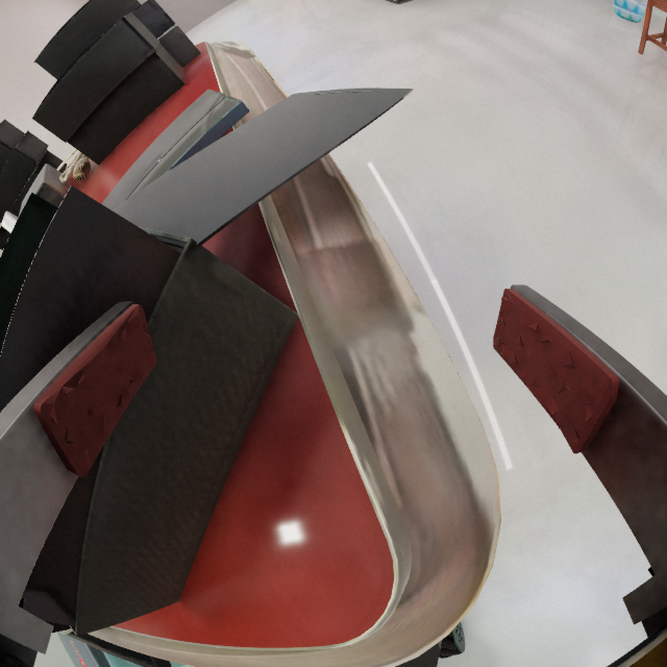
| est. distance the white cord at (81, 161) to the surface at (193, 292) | 515 millimeters. |
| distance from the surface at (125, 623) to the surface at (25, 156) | 789 millimeters. |
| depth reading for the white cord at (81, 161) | 363 millimeters. |
